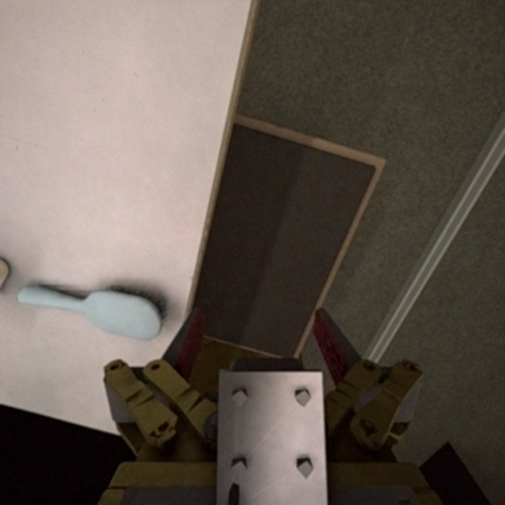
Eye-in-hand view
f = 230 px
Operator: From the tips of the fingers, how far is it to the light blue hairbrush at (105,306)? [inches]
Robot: 9.5
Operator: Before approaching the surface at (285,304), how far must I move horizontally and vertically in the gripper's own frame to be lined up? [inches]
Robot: 3.2 right and 7.8 down
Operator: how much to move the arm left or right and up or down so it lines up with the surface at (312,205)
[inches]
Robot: 5.1 right and 2.3 up
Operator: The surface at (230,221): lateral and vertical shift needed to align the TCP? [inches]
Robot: 2.2 left and 0.8 up
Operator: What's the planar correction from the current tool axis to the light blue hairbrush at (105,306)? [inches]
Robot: 8.1 left and 2.3 down
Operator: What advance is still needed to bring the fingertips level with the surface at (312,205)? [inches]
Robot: 13.9
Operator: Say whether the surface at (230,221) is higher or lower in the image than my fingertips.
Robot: higher
